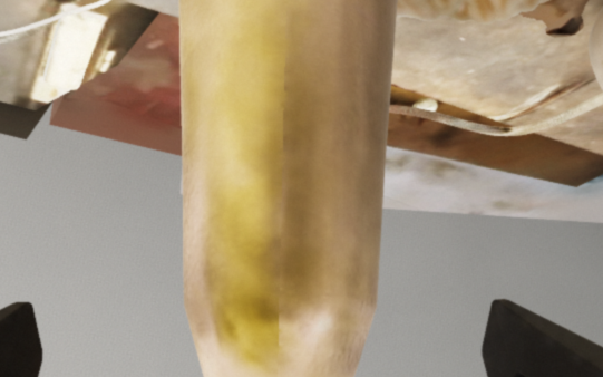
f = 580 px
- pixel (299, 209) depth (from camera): 12.2 cm
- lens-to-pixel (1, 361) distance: 9.7 cm
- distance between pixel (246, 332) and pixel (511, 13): 43.5 cm
